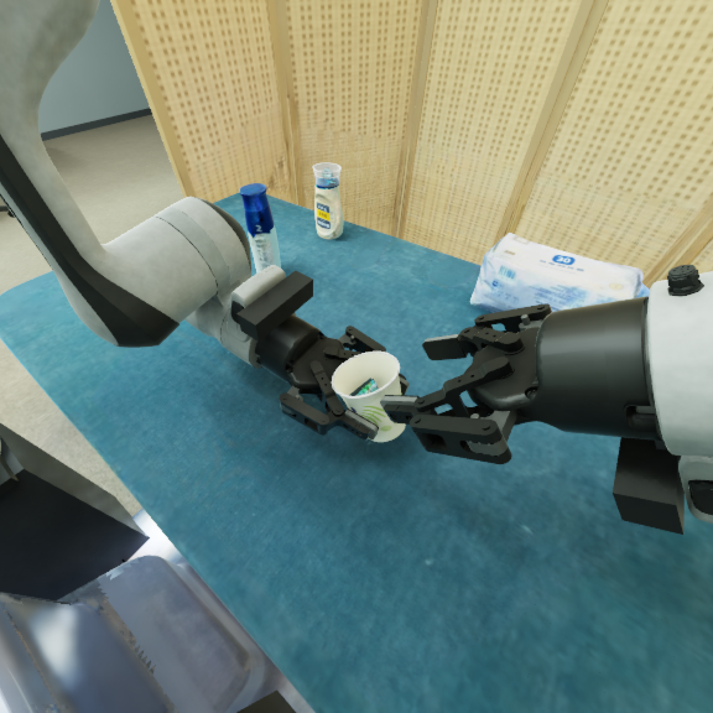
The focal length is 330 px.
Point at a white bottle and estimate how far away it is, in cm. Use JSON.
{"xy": [327, 202], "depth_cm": 70.3}
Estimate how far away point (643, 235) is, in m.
0.920
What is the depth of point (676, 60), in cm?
74.1
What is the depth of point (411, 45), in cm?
108.4
